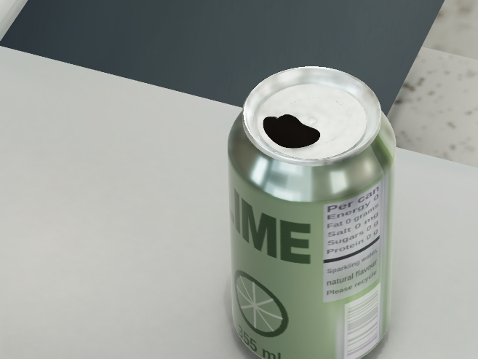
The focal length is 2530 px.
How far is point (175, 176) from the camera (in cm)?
111.0
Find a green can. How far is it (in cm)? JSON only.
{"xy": [293, 228], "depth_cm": 96.1}
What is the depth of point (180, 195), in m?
1.102
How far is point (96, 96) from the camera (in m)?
1.148
